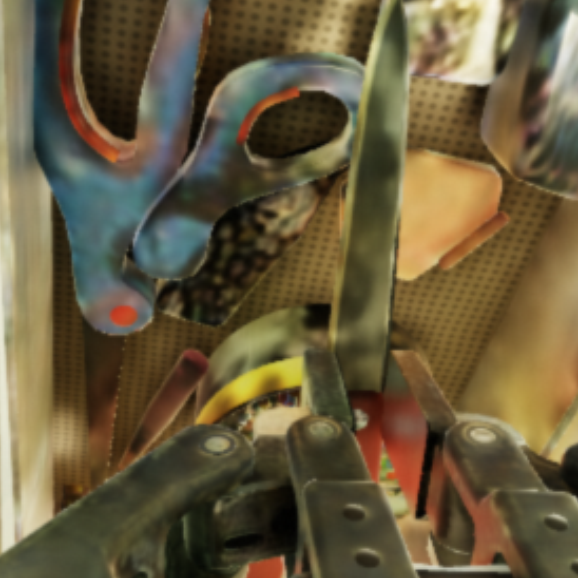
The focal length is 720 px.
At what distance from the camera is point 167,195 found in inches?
7.33

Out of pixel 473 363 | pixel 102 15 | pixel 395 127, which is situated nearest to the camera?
pixel 395 127

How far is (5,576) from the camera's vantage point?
3.31 inches

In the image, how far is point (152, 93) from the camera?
0.548 feet

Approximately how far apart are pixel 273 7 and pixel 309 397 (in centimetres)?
9.6

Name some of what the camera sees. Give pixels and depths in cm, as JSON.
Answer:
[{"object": "blue scissors", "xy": [114, 203], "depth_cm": 18.1}]

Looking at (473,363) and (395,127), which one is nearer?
(395,127)

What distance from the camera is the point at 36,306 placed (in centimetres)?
20.0

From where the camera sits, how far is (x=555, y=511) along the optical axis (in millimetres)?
99

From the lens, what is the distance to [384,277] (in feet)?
0.502

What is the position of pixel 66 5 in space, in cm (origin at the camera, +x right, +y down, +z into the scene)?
(-4.9, -6.3, 15.6)

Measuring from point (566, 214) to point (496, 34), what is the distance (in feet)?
0.213

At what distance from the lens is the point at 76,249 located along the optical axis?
19.0 cm

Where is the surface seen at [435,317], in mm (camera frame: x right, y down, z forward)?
(47, 9, 238)

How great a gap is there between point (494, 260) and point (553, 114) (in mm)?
66

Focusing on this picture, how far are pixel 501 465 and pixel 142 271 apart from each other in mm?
115

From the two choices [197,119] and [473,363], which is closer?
[197,119]

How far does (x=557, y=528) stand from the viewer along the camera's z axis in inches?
3.75
